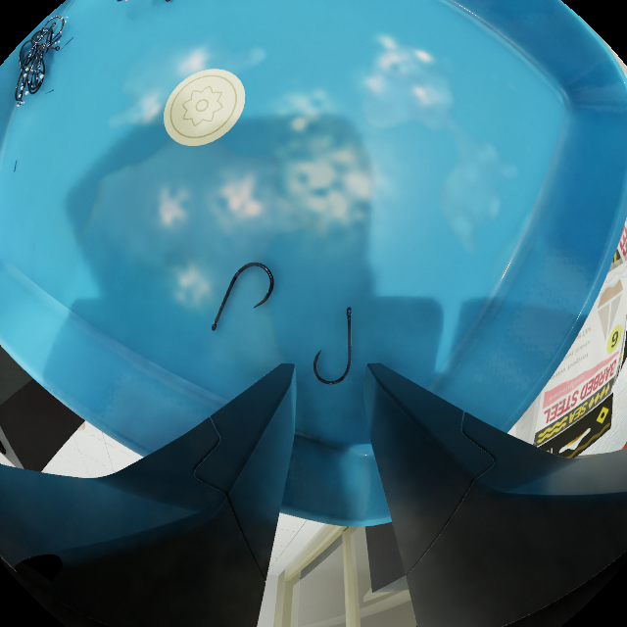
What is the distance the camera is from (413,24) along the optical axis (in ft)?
0.160

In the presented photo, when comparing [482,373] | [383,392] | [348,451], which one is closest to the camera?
[383,392]

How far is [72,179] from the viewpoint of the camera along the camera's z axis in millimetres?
67

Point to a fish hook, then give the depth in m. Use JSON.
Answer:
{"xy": [238, 272], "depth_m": 0.078}

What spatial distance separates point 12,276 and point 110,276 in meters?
0.078

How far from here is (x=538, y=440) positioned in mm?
91

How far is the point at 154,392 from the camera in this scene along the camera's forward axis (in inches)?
3.44

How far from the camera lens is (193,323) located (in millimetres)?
86

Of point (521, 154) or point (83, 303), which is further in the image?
point (83, 303)

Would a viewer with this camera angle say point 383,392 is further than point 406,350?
No

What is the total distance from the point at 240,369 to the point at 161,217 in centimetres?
5.7

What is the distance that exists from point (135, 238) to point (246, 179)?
0.042 metres

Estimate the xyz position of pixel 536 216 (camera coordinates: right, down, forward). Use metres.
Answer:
(0.077, -0.034, 0.069)

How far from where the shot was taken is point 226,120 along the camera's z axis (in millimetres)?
64

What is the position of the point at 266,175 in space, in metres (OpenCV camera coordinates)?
(-0.013, -0.039, 0.070)

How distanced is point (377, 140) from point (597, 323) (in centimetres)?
11.2

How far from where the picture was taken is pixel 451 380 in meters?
0.088

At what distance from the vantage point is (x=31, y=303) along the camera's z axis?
78 millimetres
